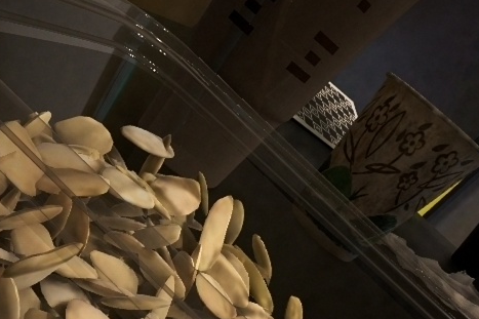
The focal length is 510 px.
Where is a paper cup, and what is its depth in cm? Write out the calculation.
Position in the image: (399, 148)
Edge pixels: (356, 119), (438, 196)
Apparent span = √((438 − 356)² + (196 − 119)²) = 112 px
Real span ≈ 7.3 cm
Depth = focal length × real span / apparent span = 510 × 7.3 / 112 = 33.2 cm
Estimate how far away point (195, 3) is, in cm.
70.1
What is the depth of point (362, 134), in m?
0.336
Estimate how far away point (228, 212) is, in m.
0.157
